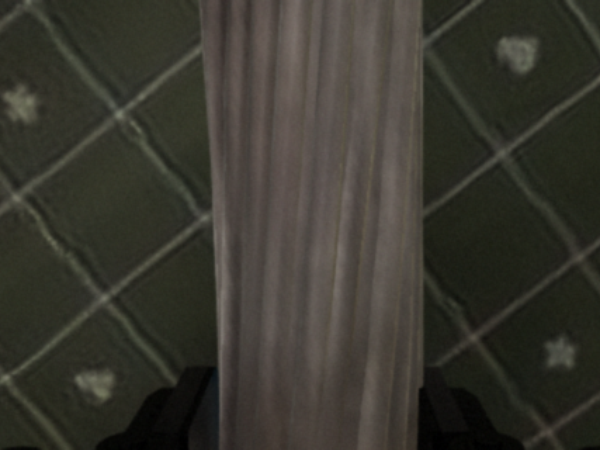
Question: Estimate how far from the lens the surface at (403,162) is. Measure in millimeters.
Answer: 130 millimeters

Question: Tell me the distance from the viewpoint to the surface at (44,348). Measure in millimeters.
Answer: 278 millimeters

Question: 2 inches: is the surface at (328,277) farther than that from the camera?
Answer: yep

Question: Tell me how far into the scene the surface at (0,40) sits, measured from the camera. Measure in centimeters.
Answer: 26.0 centimeters

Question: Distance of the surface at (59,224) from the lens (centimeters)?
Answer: 26.8 centimeters

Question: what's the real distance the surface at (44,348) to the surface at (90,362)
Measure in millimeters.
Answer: 18 millimeters

